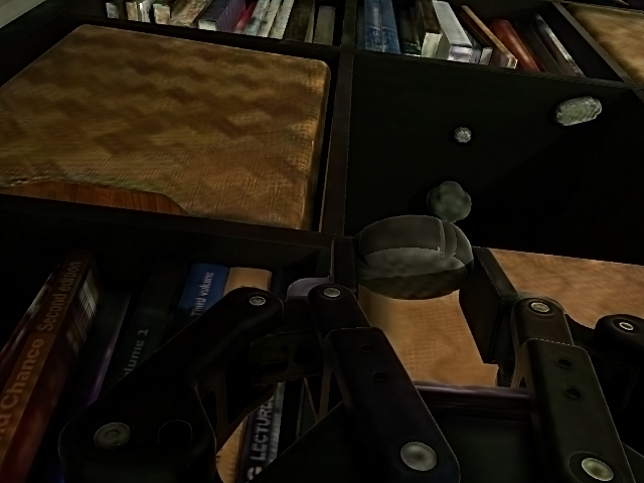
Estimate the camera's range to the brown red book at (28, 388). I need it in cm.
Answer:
26.9
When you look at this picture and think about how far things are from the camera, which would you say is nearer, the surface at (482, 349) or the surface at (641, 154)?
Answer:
surface at (482, 349)
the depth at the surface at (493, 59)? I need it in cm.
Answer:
75.0
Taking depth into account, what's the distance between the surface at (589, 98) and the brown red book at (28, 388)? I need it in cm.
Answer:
63.7
